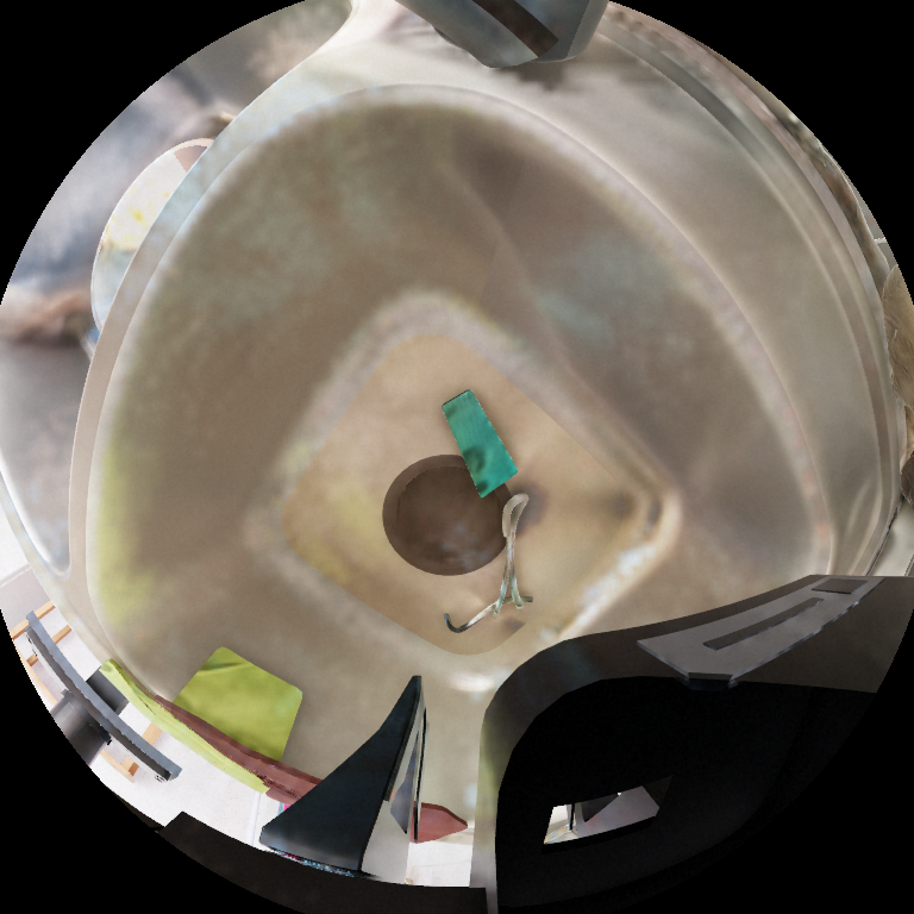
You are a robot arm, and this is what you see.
Set the gripper width for the green rectangular block at (482, 457): how wide is it?
A) 1.4 cm B) 2.7 cm
B)
What is the maximum extent of the green rectangular block at (482, 457)?
A) 3.2 cm B) 6.8 cm C) 4.7 cm D) 2.2 cm
B)
Now find how far the green rectangular block at (482, 457) is from the looped wire utensil at (512, 523).
A) 2.6 cm B) 5.6 cm C) 12.1 cm
B)
